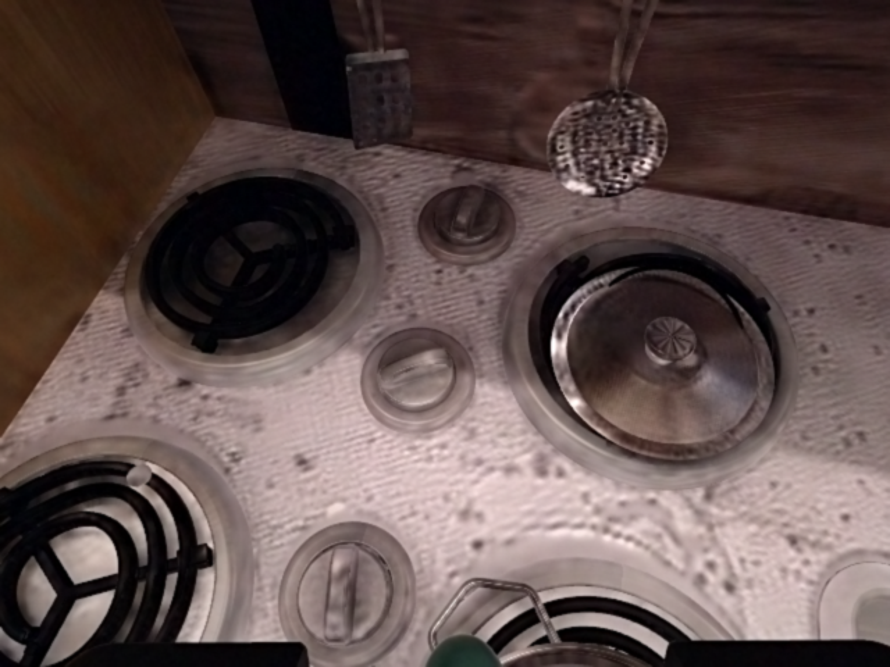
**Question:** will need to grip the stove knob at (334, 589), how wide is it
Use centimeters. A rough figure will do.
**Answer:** 4 cm

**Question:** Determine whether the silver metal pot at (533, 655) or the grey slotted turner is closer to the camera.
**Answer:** the silver metal pot

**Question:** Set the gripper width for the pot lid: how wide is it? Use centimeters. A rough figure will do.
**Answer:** 9 cm

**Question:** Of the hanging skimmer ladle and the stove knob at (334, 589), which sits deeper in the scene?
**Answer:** the hanging skimmer ladle

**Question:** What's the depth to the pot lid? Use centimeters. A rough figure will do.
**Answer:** 24 cm

